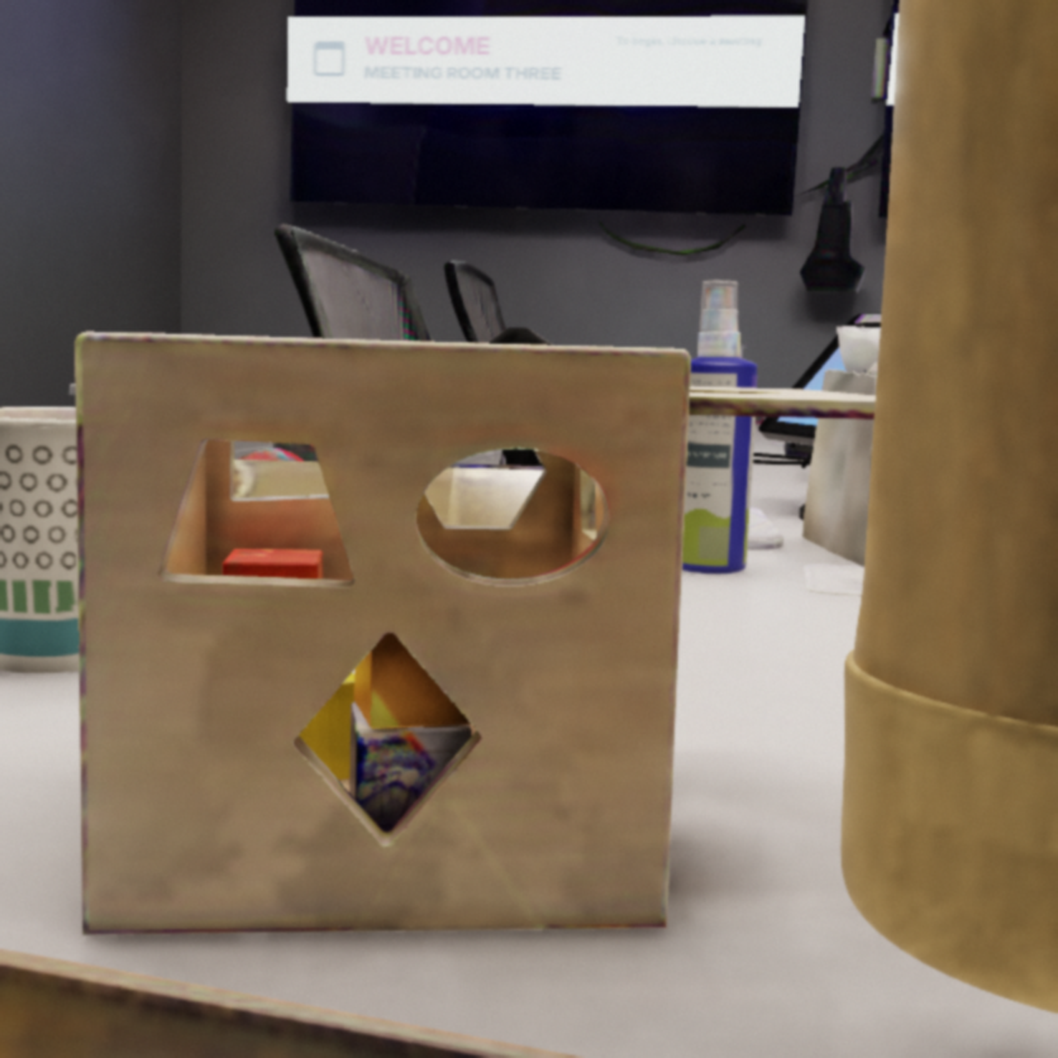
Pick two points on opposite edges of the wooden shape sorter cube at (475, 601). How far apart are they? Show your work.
True size ≈ 14.0 cm
Opposite edges: (475, 343), (475, 930)
Size in pixels = 930 - 343 = 587 px
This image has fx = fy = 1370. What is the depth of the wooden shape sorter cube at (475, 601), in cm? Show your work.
Distance = focal length · true size / size in pixels = 1370 · 14.0 / 587 = 32.7 cm
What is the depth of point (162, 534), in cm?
31.1
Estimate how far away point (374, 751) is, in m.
0.339
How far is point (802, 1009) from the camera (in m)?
0.296
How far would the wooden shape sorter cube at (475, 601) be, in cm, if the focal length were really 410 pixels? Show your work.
Distance = focal length · true size / size in pixels = 410 · 14.0 / 587 = 9.8 cm
